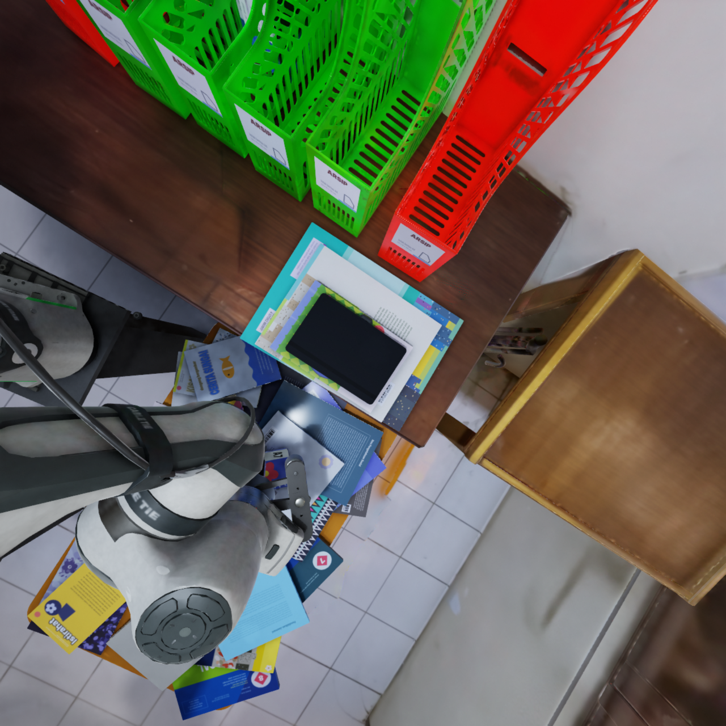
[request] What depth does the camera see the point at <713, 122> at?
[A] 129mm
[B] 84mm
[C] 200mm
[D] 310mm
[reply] D
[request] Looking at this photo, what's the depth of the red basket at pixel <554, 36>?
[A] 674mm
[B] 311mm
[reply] B
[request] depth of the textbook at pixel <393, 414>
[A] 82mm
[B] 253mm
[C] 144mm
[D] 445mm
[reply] D
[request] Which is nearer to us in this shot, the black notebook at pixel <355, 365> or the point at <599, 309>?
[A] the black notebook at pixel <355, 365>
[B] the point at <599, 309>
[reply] A
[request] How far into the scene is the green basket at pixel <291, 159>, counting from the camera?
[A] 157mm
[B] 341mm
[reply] B
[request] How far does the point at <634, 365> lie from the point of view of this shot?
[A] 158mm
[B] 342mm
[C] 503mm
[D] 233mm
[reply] C
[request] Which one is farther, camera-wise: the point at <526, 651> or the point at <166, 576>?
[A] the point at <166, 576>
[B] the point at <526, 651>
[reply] B
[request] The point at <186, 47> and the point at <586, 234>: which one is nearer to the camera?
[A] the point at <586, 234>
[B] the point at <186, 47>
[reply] B
